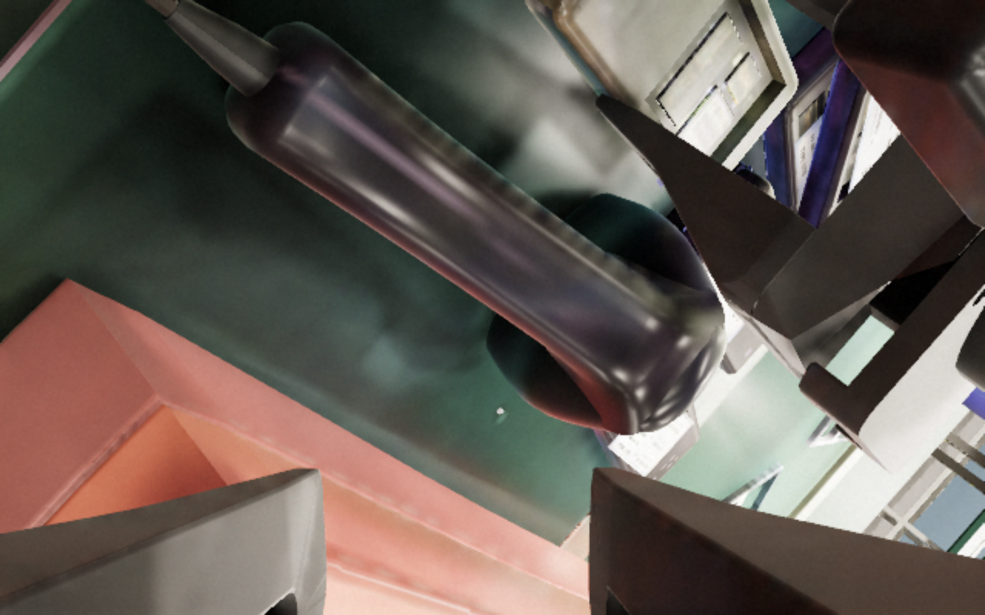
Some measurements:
The end effector points straight at the spot at pixel [343, 188] after shifting 0.024 meters to the left and 0.021 meters up.
The separation between the fingertips and the black barcode scanner near [599, 348] measures 0.133 meters.
The horizontal offset in the image from the tool tip to the spot at pixel [120, 369] is 0.063 meters to the left.
Distance from the fingertips to the spot at pixel [228, 346]: 0.145 meters.
The approach-axis offset between the TCP and the spot at pixel [343, 188] is 0.084 meters.
